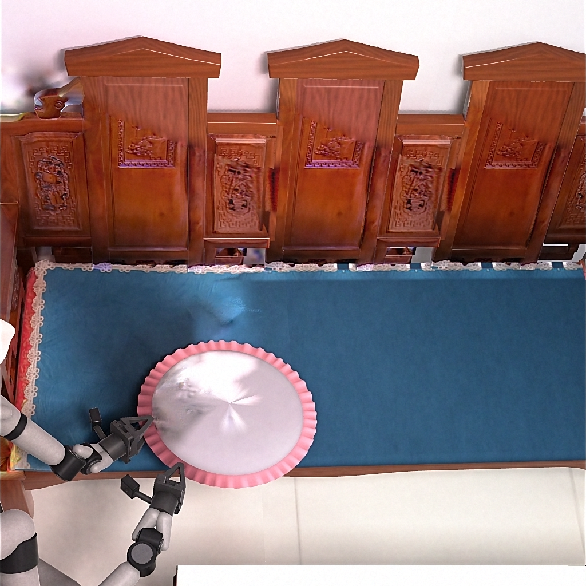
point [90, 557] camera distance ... 2.99 metres.
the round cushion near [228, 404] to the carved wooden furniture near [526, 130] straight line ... 0.99 metres.
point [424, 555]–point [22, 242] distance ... 1.36 metres.
